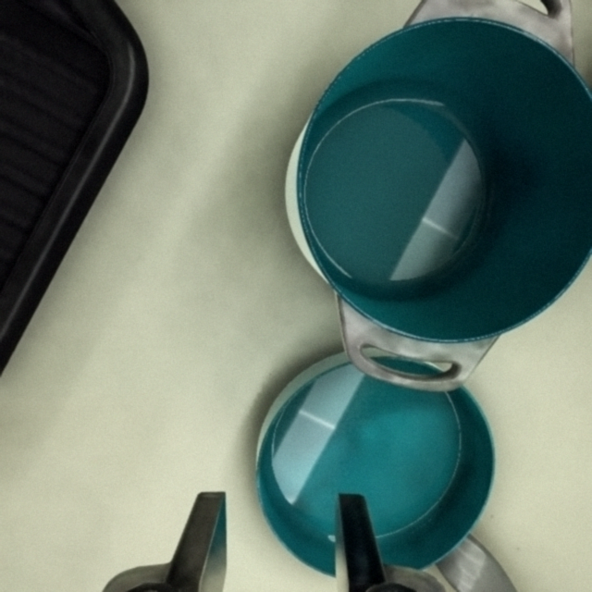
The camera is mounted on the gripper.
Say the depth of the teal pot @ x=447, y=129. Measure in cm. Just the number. 27.4
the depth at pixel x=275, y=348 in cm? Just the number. 28.5
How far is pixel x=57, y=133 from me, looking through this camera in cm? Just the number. 25.8
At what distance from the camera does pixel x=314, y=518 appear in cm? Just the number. 29.8
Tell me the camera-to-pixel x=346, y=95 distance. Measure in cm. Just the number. 26.2
